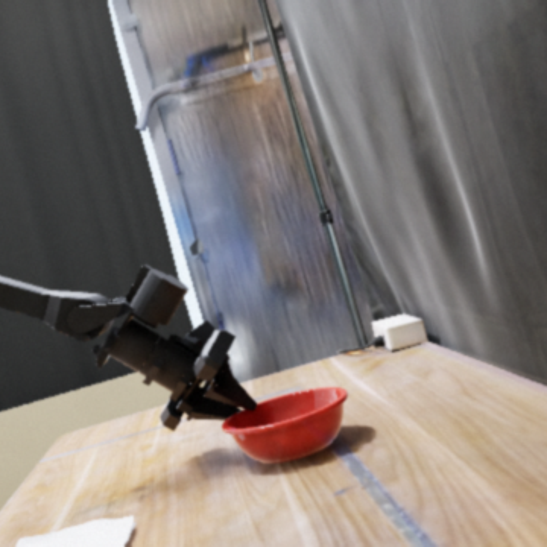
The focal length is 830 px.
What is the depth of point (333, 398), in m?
1.087
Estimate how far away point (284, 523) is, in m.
0.801
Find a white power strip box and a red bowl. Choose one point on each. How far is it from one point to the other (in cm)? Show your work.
White power strip box: at (401, 328), depth ~ 153.1 cm
Red bowl: at (281, 436), depth ~ 98.5 cm
Difference in the image plane ~ 26.3 cm
Depth difference = 153.1 - 98.5 = 54.6 cm
Distance = sqrt(difference in the image plane**2 + depth difference**2) = sqrt(26.3**2 + 54.6**2) = 60.6 cm
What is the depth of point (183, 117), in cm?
284.8
